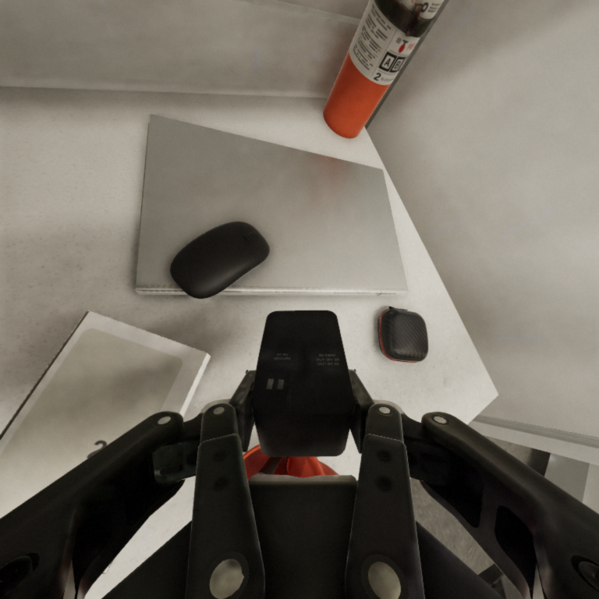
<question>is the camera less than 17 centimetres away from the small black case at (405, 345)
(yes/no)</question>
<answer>No.</answer>
